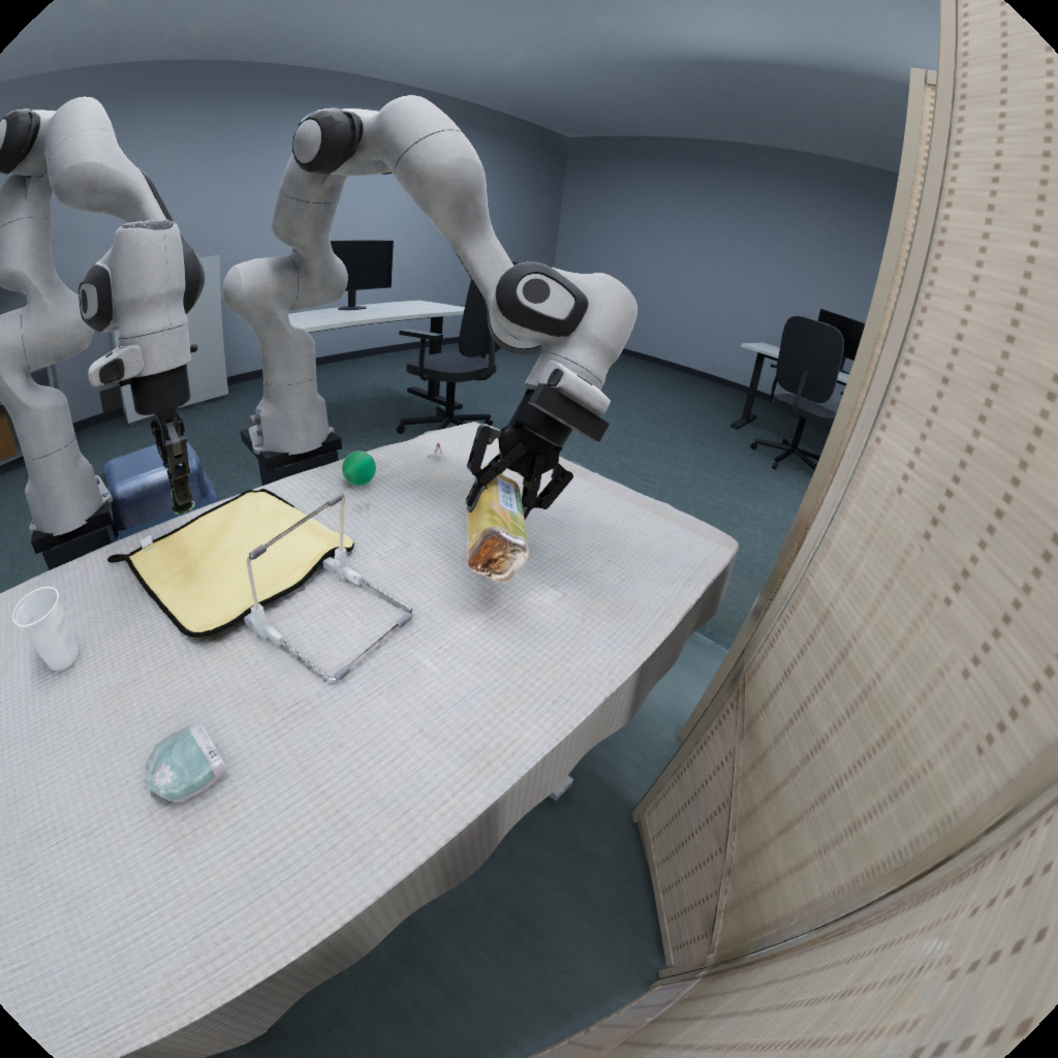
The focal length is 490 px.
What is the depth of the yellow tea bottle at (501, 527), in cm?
60.0
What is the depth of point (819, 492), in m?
0.834
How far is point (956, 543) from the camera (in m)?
0.350
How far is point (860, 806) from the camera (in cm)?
40.8
